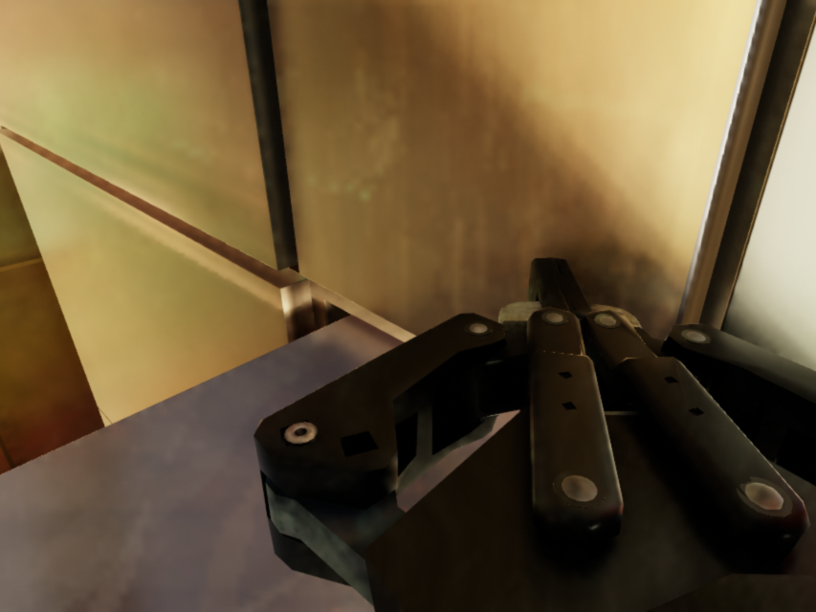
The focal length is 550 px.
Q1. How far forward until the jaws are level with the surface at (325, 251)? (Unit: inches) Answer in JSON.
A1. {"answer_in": 3.7}

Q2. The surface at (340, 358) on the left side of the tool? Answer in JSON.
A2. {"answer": true}

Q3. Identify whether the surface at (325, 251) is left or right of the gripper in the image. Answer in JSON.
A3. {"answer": "left"}

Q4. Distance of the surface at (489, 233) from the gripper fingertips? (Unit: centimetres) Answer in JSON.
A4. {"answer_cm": 3.0}

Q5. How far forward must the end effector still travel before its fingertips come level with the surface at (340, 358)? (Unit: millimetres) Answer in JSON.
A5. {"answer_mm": 68}

